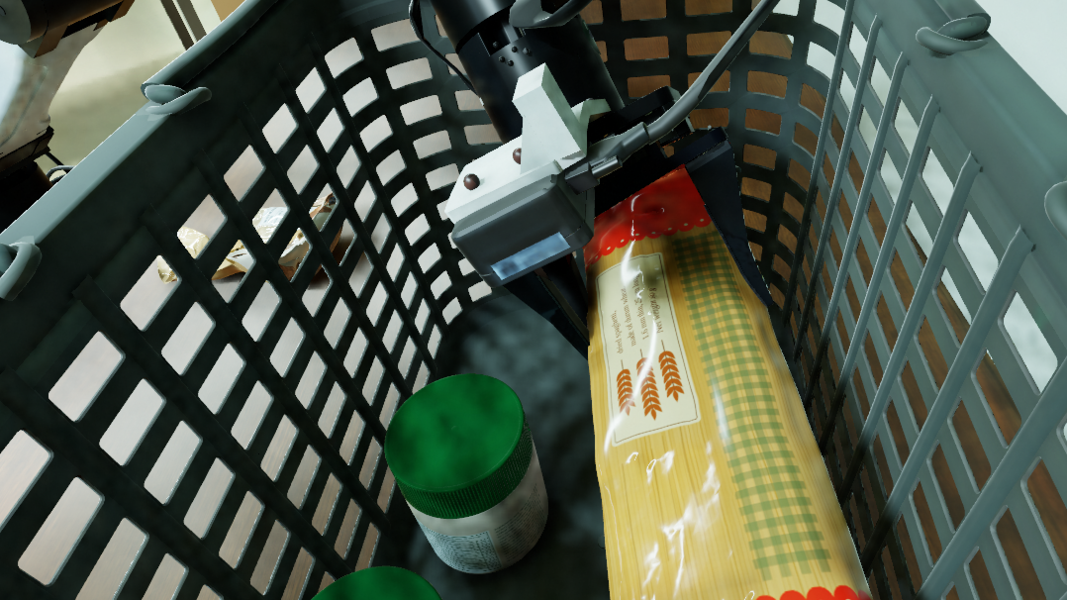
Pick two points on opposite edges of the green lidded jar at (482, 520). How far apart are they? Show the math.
Real size ≈ 6.2 cm
Edge pixels: (431, 545), (546, 491)
Size in the image = √((546 - 431)² + (545 - 491)²) = 127 px
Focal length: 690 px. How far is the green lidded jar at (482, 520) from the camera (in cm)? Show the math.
Distance from the camera = focal length · real size / size in the image = 690 · 6.2 / 127 = 33.7 cm
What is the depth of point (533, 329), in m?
0.491
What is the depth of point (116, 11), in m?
0.438
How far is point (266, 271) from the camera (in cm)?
29.4
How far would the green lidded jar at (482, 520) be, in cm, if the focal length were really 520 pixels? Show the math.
Distance from the camera = focal length · real size / size in the image = 520 · 6.2 / 127 = 25.4 cm
